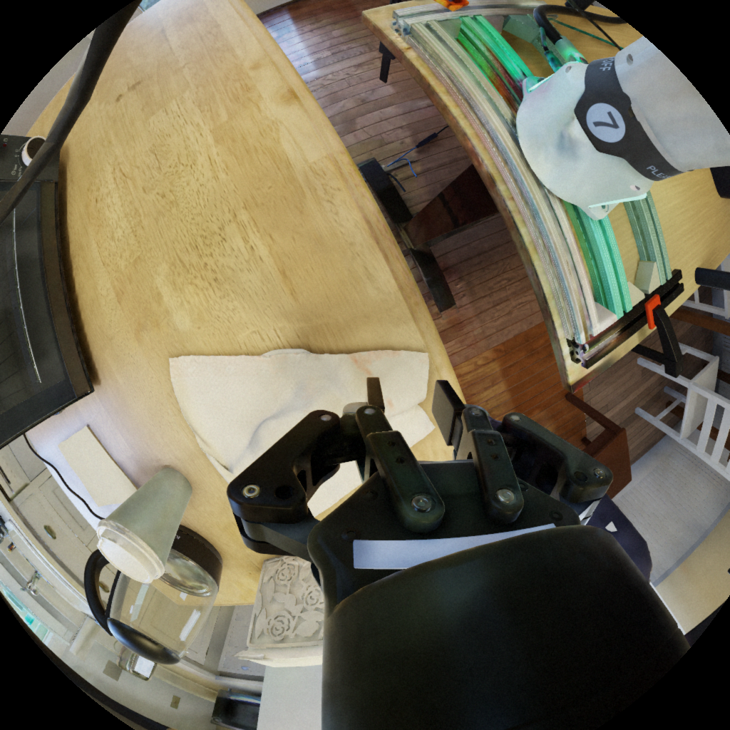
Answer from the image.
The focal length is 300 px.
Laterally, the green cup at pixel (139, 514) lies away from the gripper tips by 10.5 in left.
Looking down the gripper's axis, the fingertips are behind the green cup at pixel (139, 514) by 0.3 in.
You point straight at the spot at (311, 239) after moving 2.7 in left and 3.7 in up.
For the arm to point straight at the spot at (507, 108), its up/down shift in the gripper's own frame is 10.3 in up.
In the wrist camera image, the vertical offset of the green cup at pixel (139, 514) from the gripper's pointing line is 6.1 in down.
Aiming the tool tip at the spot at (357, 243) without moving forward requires 1.1 in left and 3.5 in up.
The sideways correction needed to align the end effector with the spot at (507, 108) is 5.3 in right.
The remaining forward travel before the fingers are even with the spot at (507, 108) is 5.4 in.
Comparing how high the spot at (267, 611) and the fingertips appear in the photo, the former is lower.
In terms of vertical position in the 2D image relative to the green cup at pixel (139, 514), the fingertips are further up.
